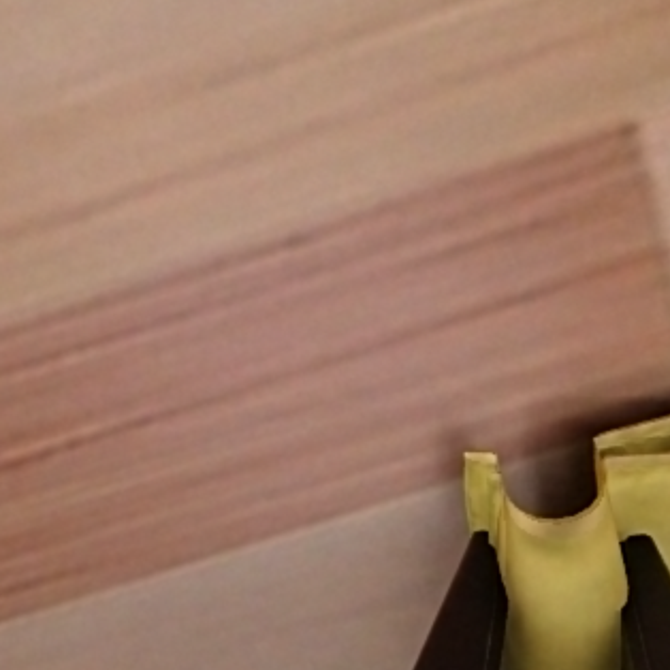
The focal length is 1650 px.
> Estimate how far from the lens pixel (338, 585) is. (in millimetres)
approx. 152 millimetres
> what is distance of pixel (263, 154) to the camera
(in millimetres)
approx. 120 millimetres
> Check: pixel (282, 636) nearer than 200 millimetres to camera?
yes
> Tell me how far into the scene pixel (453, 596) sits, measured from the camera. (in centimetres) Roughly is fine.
approx. 13 centimetres
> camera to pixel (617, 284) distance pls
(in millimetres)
approx. 131 millimetres
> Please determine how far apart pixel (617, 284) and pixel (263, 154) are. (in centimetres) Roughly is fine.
approx. 3 centimetres
